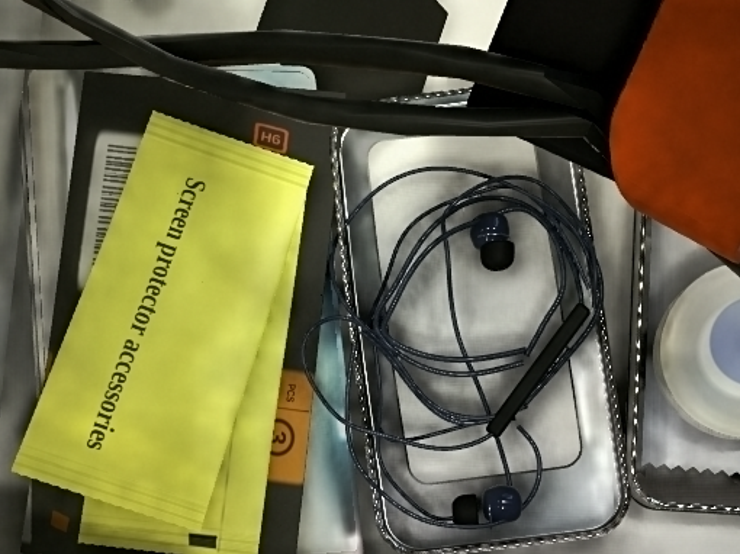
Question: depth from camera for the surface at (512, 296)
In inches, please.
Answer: 23.6

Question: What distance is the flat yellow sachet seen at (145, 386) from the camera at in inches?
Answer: 22.8

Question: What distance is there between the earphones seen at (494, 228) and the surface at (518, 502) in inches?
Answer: 3.6

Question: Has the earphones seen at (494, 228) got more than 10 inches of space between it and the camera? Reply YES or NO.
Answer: YES

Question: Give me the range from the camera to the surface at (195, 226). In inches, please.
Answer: 23.2

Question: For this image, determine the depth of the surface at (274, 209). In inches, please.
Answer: 23.3

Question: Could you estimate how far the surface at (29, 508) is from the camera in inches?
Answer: 22.8

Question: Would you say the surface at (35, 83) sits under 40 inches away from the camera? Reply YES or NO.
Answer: YES

